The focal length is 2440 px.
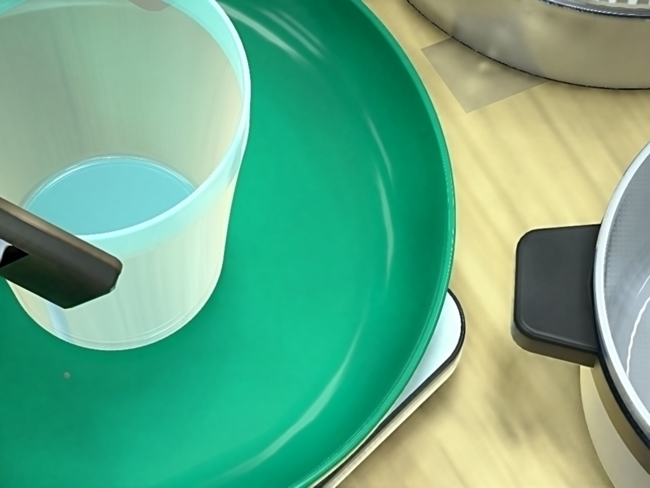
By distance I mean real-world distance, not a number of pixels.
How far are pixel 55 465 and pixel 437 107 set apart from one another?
15.6cm

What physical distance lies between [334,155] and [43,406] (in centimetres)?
10.2

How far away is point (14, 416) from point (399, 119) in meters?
0.125

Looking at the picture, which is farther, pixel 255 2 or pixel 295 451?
pixel 255 2

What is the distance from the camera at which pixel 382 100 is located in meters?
0.636

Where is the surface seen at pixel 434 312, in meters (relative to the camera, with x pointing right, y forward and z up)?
(0.027, 0.593, -0.017)

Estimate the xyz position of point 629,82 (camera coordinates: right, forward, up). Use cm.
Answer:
(8.4, 67.6, 4.5)

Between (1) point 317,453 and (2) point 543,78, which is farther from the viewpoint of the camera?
(2) point 543,78

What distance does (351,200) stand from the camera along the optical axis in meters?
0.631

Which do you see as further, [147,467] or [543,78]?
[543,78]

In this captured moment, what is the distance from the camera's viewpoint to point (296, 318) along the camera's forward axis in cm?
61.6

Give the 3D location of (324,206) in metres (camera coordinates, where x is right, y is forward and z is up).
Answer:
(0.000, 0.630, 0.010)

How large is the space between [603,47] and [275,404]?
5.48 inches

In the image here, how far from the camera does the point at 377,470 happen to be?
627 millimetres

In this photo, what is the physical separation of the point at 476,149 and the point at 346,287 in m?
0.072

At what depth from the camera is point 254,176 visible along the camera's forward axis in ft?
2.079

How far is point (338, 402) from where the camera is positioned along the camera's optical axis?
0.604m

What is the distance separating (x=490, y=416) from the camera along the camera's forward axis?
63.5cm

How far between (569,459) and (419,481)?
0.130 feet

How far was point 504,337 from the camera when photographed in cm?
64.5

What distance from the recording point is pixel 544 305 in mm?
591
